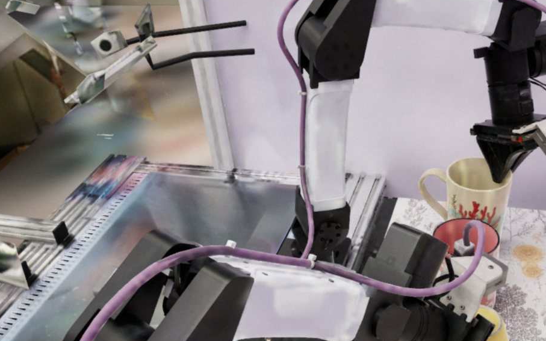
Which is farther out, the spot at pixel (267, 103) or the spot at pixel (303, 279)? Answer: the spot at pixel (267, 103)
From the spot at pixel (304, 107), how far is the spot at pixel (338, 305)? A rough figure will do. Answer: approx. 37 cm
Tell me the distance from the viewpoint to the spot at pixel (364, 175). A rough figure will do. Answer: approx. 129 cm
Where along the depth axis is the spot at pixel (436, 133), counting from the camera? A rough figure will do. Answer: approx. 119 cm
How far away from the viewer does the spot at pixel (439, 30) sit? A rough figure will do. Answer: approx. 109 cm
When you look at this picture and think about how far things are from the camera, which would you say is nearer, the spot at pixel (338, 305) or the spot at pixel (304, 107)? Answer: the spot at pixel (338, 305)
Estimate, in the real 3D scene, the distance from the spot at pixel (303, 279) to the spot at pixel (267, 103). A rough figure will do. Answer: approx. 77 cm
